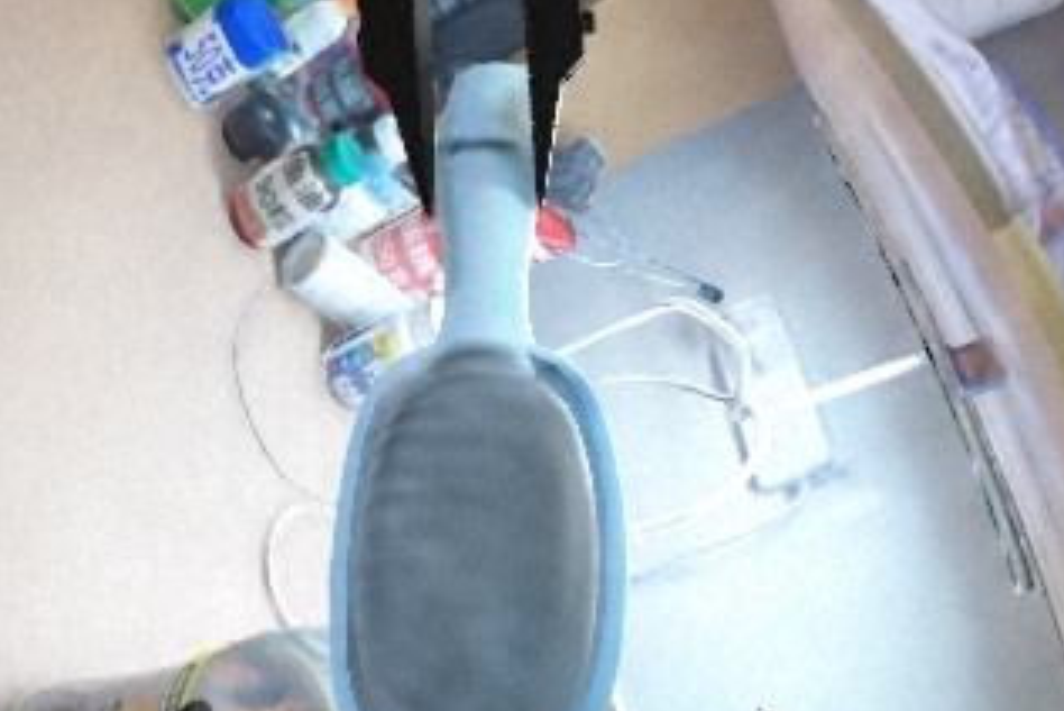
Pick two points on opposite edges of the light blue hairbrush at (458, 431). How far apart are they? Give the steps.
True size ≈ 4.8 cm
Endpoints: (351, 431), (608, 431)
Apparent size = 608 - 351 = 257 px
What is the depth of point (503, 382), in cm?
13.8
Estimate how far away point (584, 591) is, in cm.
11.9
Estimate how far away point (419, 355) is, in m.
0.149
